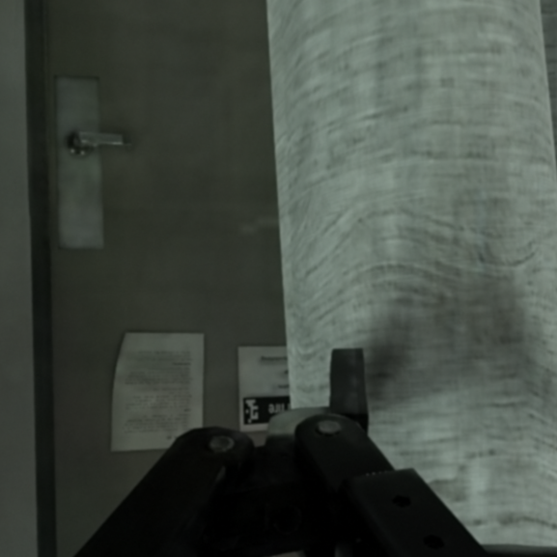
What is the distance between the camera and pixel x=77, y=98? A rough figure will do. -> 1.7 m
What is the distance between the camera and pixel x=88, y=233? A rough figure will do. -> 1.7 m
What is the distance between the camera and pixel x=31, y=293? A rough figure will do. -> 1.6 m
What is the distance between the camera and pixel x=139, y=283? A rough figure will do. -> 1.7 m
